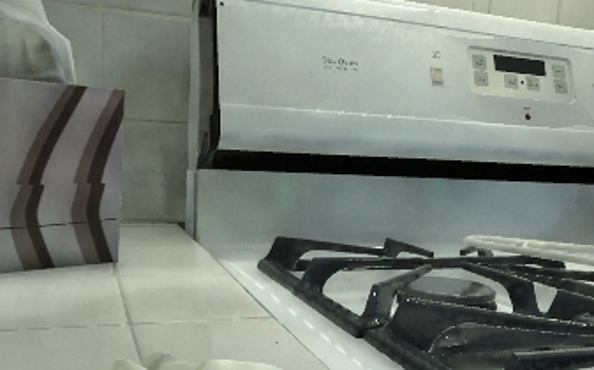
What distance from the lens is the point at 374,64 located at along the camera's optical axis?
61.7 cm

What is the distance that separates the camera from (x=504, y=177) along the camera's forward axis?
2.391ft

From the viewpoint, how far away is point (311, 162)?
64.3 centimetres

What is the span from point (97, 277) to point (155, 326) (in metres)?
0.12

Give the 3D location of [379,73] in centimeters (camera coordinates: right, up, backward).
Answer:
(8.3, 11.0, -61.7)

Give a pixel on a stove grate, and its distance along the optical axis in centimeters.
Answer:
(279, 265), 54.0 centimeters

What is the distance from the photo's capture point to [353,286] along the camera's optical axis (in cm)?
55.0

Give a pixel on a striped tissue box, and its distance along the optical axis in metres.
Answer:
[41,150], 0.415 metres

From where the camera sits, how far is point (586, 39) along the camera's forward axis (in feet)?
2.38

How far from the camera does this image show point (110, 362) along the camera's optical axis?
263 millimetres

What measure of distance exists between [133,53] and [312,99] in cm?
20.7

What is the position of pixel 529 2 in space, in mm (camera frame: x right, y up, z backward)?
(305, 235, -815)

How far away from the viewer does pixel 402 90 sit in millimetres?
621

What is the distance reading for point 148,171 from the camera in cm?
66.8
